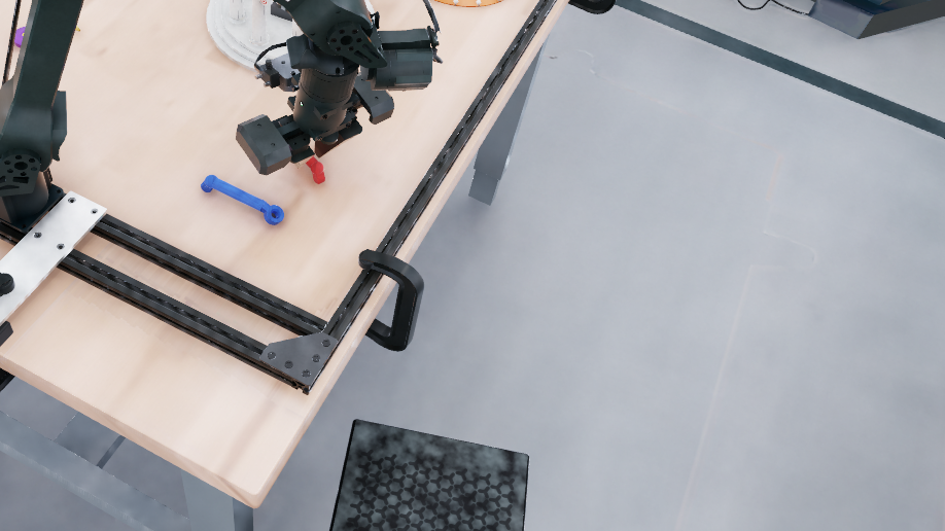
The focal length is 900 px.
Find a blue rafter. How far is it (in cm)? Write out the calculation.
Pixel: (268, 209)
Opposite edges: (203, 180), (283, 219)
Size in the image = √((283 - 203)² + (219 - 180)²) = 89 px
Actual size ≈ 10.2 cm
Depth = focal length · actual size / size in the image = 900 · 10.2 / 89 = 103.1 cm
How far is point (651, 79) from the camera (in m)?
2.562
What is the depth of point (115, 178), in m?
1.045
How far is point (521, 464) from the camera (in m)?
1.169
